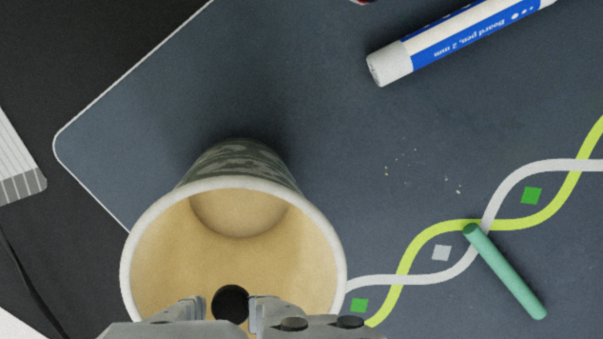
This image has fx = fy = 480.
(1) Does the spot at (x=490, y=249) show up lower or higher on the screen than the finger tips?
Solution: higher
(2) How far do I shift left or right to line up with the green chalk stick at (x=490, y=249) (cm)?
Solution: right 13.3
